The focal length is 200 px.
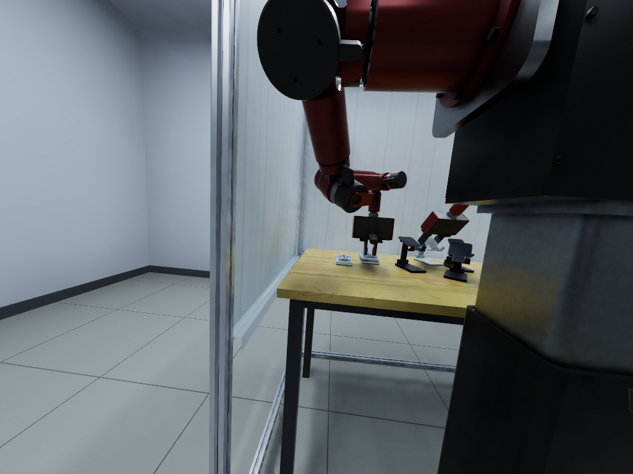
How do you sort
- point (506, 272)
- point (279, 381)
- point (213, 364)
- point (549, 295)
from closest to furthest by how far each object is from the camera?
point (549, 295), point (506, 272), point (213, 364), point (279, 381)

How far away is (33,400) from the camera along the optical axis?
0.897 metres

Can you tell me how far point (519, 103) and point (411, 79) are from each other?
12.9cm

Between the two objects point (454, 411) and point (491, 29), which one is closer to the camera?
point (491, 29)

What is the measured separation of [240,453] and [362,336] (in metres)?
1.030

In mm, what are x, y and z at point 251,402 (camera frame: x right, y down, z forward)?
(-317, 805, 965)

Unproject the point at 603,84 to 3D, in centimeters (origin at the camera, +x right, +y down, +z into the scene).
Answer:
(26.3, -14.0, 18.1)

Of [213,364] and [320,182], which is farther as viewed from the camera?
[320,182]

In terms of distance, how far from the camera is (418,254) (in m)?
0.906

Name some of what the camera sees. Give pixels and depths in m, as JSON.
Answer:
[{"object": "black phone stand", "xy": [458, 273], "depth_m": 0.741}]

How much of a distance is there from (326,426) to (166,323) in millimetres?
1388

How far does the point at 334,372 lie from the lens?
3.874 feet

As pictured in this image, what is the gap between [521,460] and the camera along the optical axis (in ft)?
0.841

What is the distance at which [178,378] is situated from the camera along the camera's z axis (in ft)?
3.501

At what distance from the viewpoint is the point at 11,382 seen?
3.191 ft

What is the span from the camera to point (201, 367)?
114.6cm

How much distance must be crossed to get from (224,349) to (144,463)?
2.773 ft

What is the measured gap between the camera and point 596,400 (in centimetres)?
22.7
